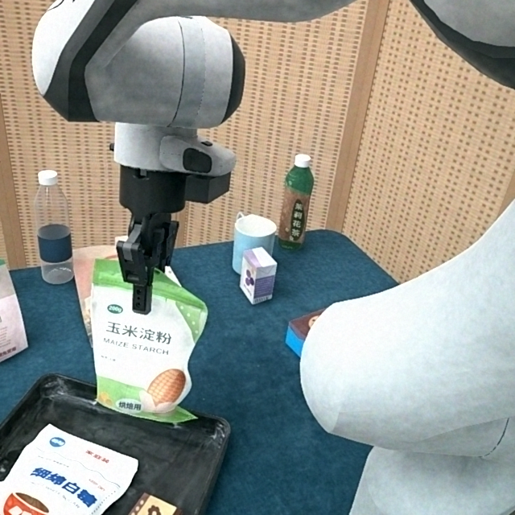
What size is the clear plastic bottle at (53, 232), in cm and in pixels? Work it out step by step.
Real size ~ 21.6 cm
Edges: (47, 170), (59, 283)
Size in pixels = sqrt((59 - 47)**2 + (283 - 170)**2) = 114 px
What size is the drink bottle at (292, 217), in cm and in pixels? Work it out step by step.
Real size ~ 19.2 cm
Edges: (287, 250), (302, 167)
Size in pixels = sqrt((302 - 287)**2 + (250 - 167)**2) = 84 px
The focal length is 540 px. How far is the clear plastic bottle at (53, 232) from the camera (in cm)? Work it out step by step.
Distance from the camera = focal length * real size / size in pixels = 540 * 21.6 / 114 = 102.3 cm
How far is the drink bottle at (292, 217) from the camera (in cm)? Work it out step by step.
Distance from the camera = focal length * real size / size in pixels = 540 * 19.2 / 84 = 123.4 cm
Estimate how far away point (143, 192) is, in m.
0.58
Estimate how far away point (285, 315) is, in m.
1.01
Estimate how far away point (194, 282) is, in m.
1.08
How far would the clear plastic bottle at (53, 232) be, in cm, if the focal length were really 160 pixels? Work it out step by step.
Distance from the camera = focal length * real size / size in pixels = 160 * 21.6 / 114 = 30.3 cm
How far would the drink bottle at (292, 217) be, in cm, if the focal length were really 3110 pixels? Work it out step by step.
Distance from the camera = focal length * real size / size in pixels = 3110 * 19.2 / 84 = 710.9 cm
